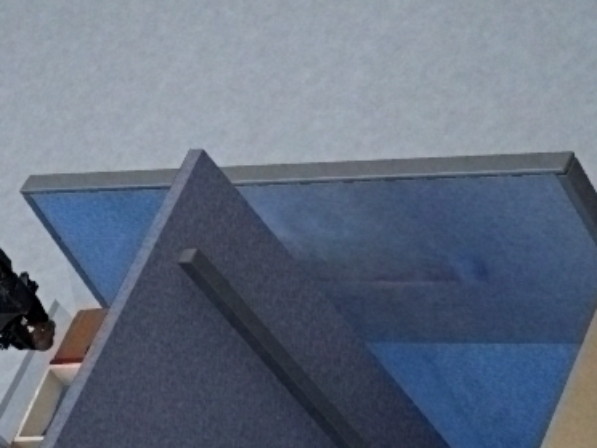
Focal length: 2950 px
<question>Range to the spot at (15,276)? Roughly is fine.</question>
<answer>355cm</answer>
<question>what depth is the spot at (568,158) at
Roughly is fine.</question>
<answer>334cm</answer>
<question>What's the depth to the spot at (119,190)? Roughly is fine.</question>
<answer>376cm</answer>
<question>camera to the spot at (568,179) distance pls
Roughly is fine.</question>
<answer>334cm</answer>
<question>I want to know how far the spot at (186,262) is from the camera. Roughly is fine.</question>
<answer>328cm</answer>
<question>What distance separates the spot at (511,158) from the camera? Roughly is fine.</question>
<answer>339cm</answer>
